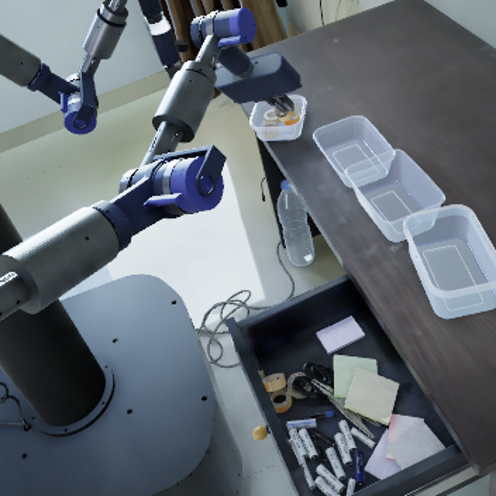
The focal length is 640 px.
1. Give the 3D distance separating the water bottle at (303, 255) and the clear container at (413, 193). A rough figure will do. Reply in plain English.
My estimate is 88 cm.
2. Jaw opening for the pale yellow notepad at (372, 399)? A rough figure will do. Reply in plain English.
My estimate is 7 cm.
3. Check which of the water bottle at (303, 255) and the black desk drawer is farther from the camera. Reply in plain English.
I think the water bottle.
